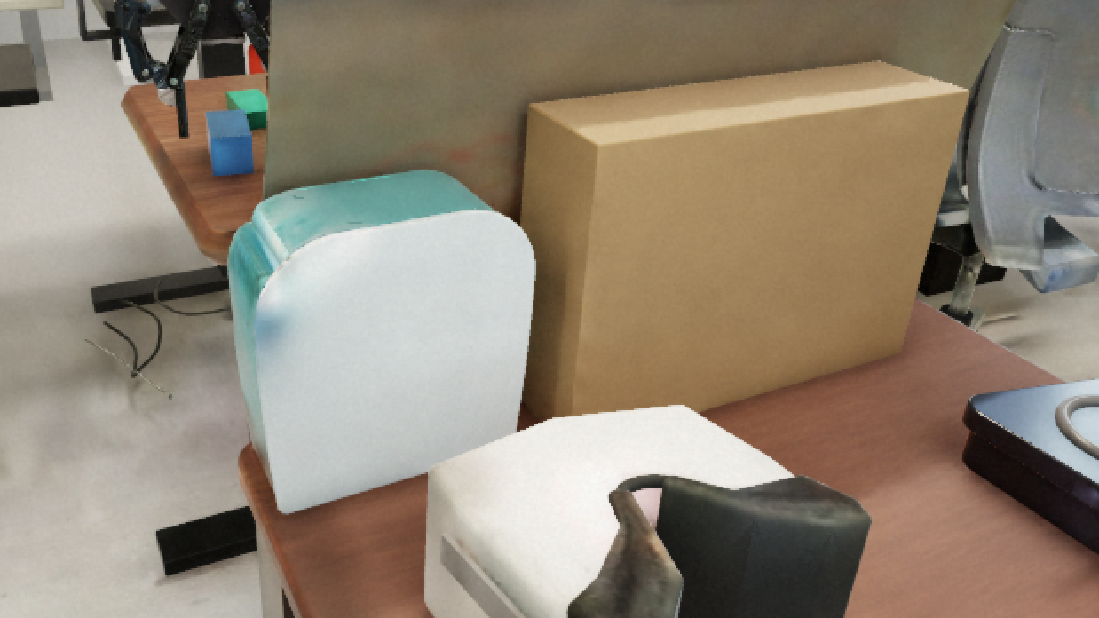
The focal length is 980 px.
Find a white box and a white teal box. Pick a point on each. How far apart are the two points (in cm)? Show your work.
White box: at (537, 510), depth ≈ 46.0 cm
White teal box: at (412, 316), depth ≈ 56.9 cm
Difference across the image ≈ 10.3 cm
Depth difference = 56.9 - 46.0 = 10.9 cm
Total distance = √(difference across the image² + depth difference²) = √(10.3² + 10.9²) = 15.0 cm
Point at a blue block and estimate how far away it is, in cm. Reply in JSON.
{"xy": [222, 142], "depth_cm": 68.9}
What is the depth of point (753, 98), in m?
0.65
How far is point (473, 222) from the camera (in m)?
0.56
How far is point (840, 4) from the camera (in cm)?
69.5
